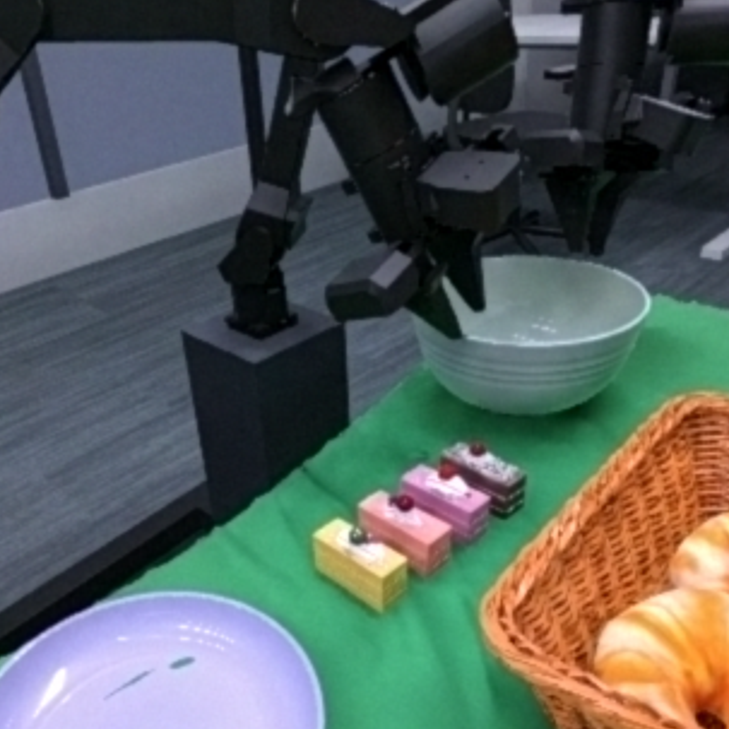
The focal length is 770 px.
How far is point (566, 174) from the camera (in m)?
0.660
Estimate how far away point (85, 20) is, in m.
0.465
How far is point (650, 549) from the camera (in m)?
0.487
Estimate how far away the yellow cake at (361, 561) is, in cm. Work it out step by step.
True size ~ 7.1 cm
Edges: (317, 531), (406, 593)
Size in pixels = sqrt((406 - 317)**2 + (593 - 531)**2) = 108 px
Depth = focal length * true size / size in pixels = 770 * 7.1 / 108 = 50.6 cm
